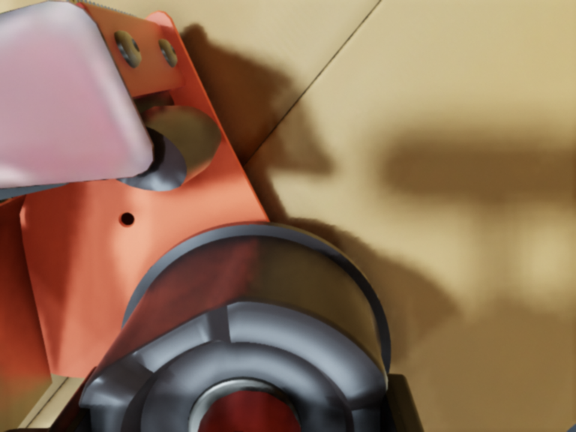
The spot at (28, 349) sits 17.7 cm from the camera.
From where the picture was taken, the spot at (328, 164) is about 18.7 cm away.
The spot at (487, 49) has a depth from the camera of 17.6 cm.
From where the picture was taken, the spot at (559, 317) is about 19.8 cm away.
